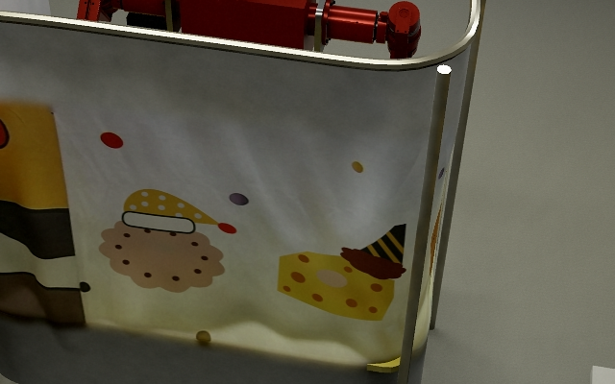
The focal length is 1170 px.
**Check which of the point at column 402, row 37 and the point at column 556, row 134 is farther from the camera. Use a full sentence.**
Between the point at column 402, row 37 and the point at column 556, row 134, the one lying at greater depth is the point at column 556, row 134.

**Ranking the point at column 446, row 353 and the point at column 559, row 86 by distance from the camera, which comes out farther? Use a full sentence.**
Between the point at column 446, row 353 and the point at column 559, row 86, the more distant from the lens is the point at column 559, row 86.

**How far away from the viewer does the point at column 517, row 307 sit? Use a full sentence.**
The point at column 517, row 307 sits 374 cm from the camera.

**What distance separates the point at column 578, row 370 from the point at column 517, row 307? Use a full sentence.**
The real-world distance between the point at column 578, row 370 and the point at column 517, row 307 is approximately 29 cm.

